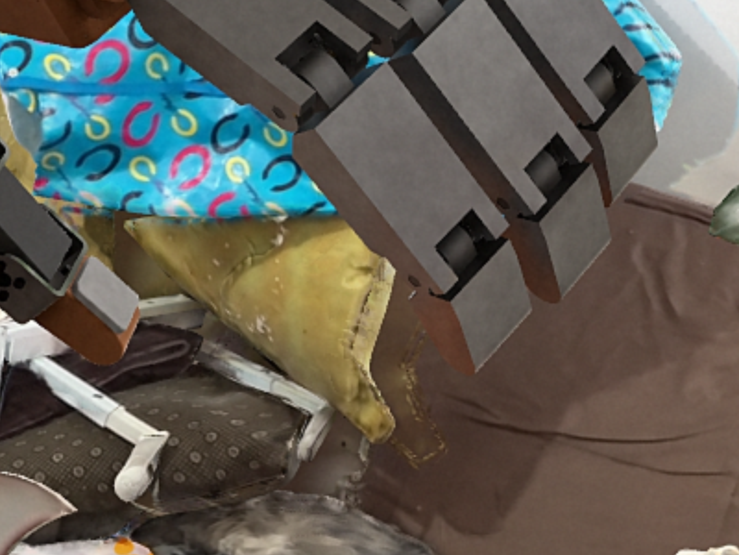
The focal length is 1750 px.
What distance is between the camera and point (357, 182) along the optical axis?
1.649 feet

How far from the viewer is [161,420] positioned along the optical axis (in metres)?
1.677

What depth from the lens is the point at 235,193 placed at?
165.7 centimetres

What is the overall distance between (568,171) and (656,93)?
1.152 meters

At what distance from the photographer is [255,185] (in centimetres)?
165.5

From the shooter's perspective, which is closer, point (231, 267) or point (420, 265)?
point (420, 265)

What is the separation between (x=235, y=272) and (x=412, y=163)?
123.9 centimetres

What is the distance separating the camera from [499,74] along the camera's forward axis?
52.7 centimetres

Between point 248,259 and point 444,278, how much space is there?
1222 millimetres

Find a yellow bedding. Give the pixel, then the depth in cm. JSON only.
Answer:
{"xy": [305, 326], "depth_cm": 172.3}

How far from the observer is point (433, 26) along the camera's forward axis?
0.521 meters

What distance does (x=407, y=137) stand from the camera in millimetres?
511

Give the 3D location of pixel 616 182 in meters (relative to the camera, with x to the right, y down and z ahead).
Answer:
(0.080, -0.031, 0.570)

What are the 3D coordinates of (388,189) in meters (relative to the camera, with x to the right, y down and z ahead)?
(0.006, -0.025, 0.507)

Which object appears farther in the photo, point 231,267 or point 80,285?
point 231,267

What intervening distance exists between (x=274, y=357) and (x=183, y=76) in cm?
32.5

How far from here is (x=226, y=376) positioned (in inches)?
72.08
